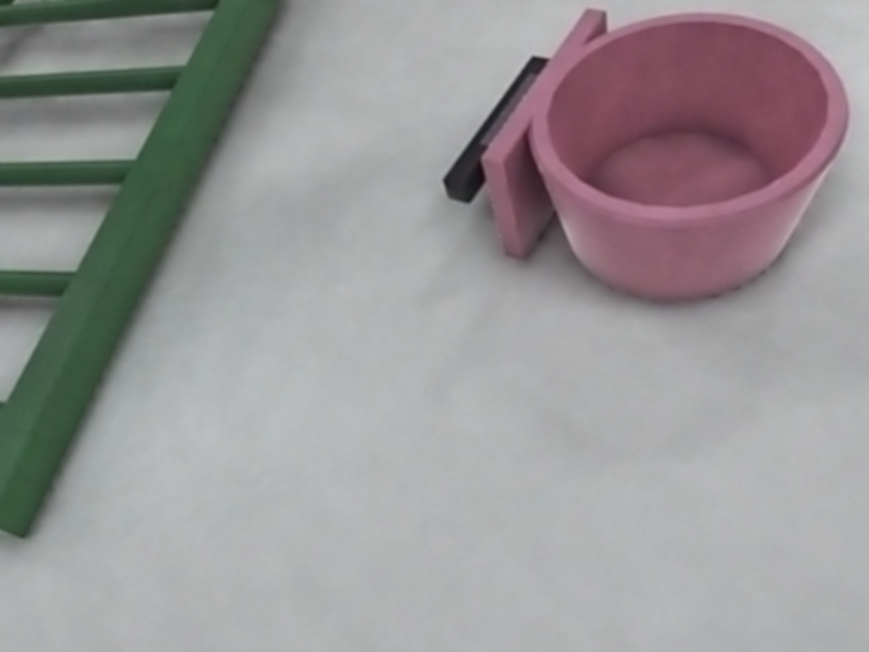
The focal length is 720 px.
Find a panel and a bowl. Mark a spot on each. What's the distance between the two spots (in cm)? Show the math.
Panel: at (72, 344), depth ≈ 11.9 cm
Bowl: at (701, 145), depth ≈ 12.1 cm
Difference in the image plane ≈ 11.0 cm
Depth difference = 12.1 - 11.9 = 0.2 cm
Total distance = sqrt(difference in the image plane^2 + depth difference^2) = sqrt(11.0^2 + 0.2^2) = 11.0 cm
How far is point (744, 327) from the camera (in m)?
0.107
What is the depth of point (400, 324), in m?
0.120
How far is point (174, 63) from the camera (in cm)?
17.2
